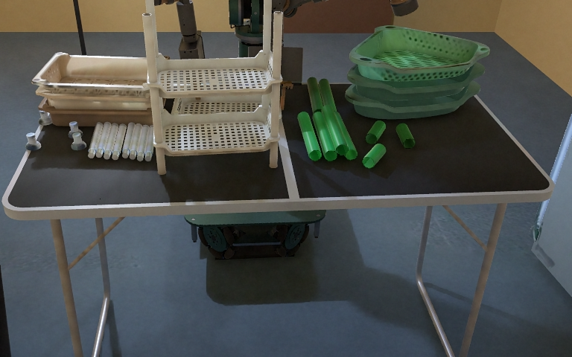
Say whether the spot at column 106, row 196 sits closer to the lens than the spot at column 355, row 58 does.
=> yes
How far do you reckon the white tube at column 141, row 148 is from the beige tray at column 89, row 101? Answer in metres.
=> ~0.20 m
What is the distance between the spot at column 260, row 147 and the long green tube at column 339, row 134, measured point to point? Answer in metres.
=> ~0.20 m
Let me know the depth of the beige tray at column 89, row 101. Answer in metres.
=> ~1.40 m
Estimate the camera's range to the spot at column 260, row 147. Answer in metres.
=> ~1.27 m
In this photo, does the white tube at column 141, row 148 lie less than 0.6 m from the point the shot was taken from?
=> no
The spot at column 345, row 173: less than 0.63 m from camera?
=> no
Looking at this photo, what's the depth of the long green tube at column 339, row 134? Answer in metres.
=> ~1.36 m
